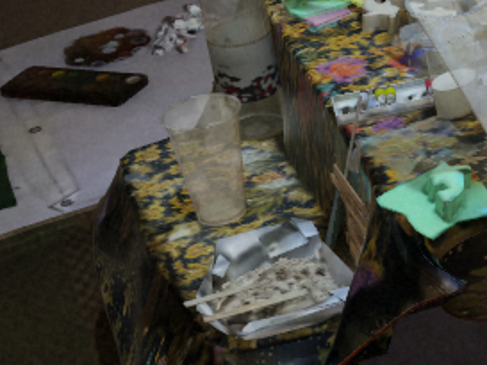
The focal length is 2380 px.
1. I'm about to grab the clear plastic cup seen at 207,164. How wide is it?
0.2 ft
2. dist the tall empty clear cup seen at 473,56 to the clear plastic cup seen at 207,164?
1.1 ft
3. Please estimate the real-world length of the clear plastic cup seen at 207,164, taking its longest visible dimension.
0.4 ft
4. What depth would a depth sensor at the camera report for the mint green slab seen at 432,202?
6.8 ft
